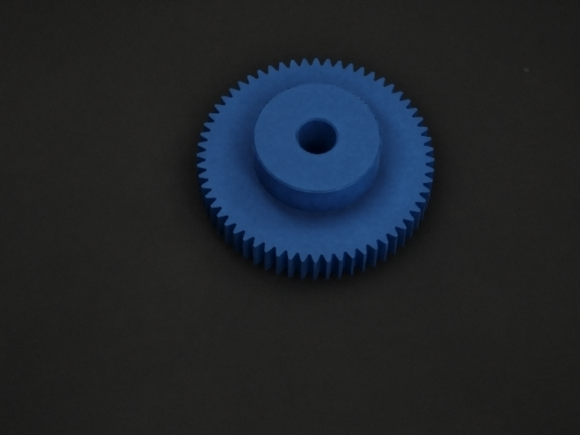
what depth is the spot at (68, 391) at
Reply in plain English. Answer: Looks like 0.450 m.
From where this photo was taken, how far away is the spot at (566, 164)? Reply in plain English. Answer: Around 0.484 m.
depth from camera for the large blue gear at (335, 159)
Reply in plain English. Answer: 0.461 m from the camera.
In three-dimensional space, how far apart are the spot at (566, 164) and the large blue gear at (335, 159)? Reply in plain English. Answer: approx 0.067 m
